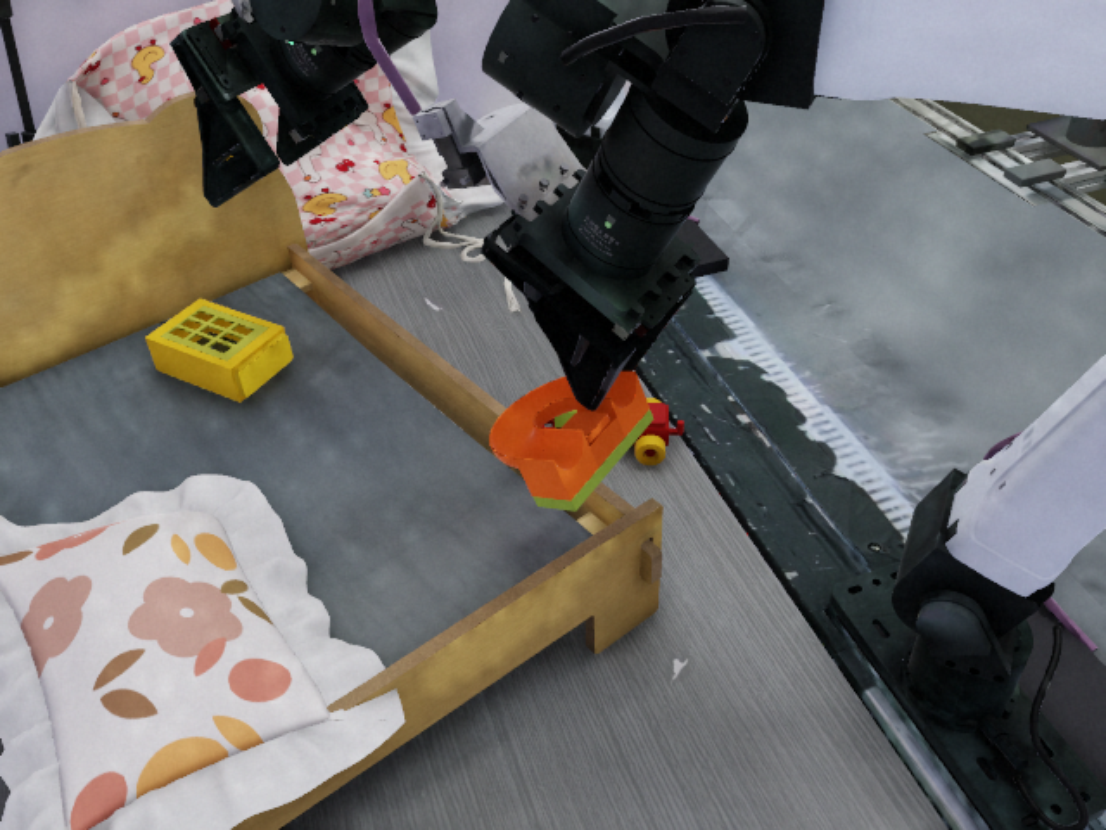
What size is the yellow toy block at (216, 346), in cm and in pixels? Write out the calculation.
Physical span ~ 10.7 cm
Endpoints: (160, 325), (279, 371)
Span in pixels = sqrt((279 - 160)**2 + (371 - 325)**2) = 128 px
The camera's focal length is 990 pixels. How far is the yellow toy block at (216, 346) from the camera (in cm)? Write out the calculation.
Depth = focal length * physical span / span in pixels = 990 * 10.7 / 128 = 82.8 cm
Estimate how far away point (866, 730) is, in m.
0.64
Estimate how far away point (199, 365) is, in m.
0.80
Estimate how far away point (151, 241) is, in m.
0.85
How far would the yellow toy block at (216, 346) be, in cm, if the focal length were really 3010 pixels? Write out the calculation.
Depth = focal length * physical span / span in pixels = 3010 * 10.7 / 128 = 251.6 cm
